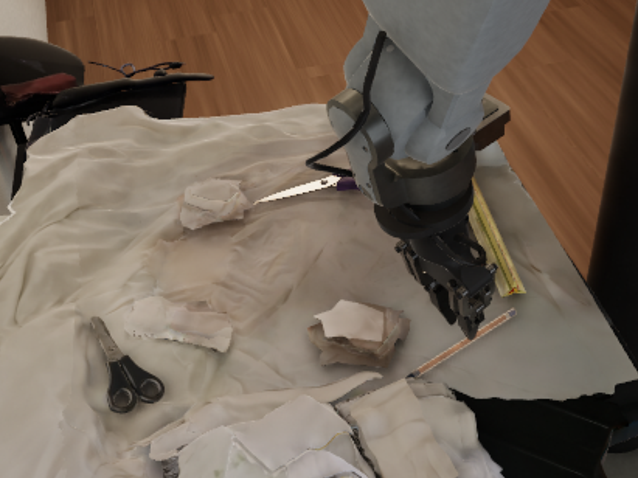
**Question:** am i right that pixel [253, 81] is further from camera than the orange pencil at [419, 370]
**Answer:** Yes

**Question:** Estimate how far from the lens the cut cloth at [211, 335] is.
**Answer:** 0.892 m

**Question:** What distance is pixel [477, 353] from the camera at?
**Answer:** 0.864 m

